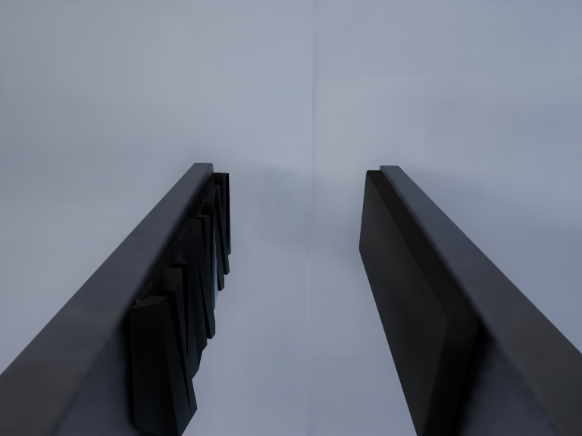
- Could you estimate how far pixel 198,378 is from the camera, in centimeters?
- About 10.8 cm.
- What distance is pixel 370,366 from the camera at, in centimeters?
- The depth is 10.9 cm.
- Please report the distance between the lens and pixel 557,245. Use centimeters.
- Its depth is about 10.8 cm.
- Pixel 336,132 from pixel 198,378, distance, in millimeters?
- Roughly 76 mm.
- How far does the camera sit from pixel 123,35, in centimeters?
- About 10.1 cm from the camera.
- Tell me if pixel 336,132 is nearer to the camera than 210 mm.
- Yes.
